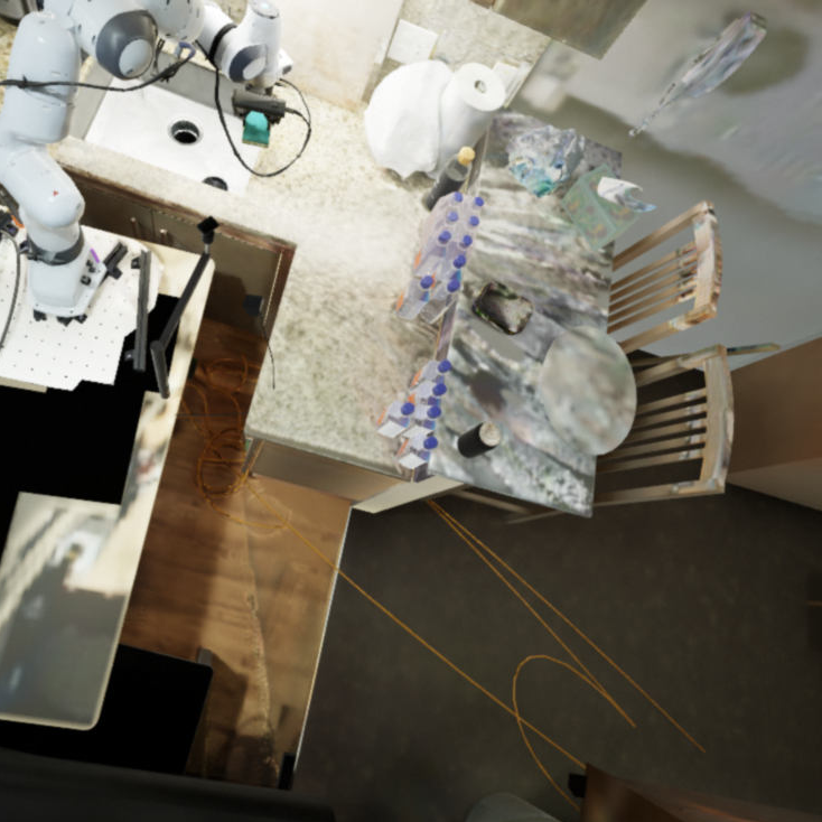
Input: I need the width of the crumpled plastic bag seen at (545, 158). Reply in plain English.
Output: It measures about 0.7 feet.
